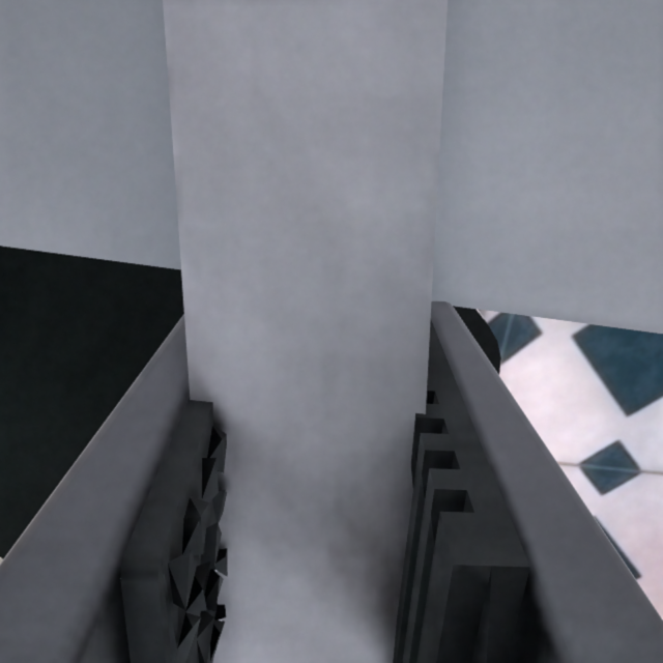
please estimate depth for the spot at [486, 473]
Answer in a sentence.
It's 3.8 cm away.
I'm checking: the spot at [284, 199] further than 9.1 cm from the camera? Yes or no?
no
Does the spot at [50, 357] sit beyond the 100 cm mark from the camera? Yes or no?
no
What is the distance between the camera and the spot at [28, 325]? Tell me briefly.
Maybe 53.3 cm.
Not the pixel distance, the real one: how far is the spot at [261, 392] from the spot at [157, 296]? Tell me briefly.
Straight line: 50.0 cm.
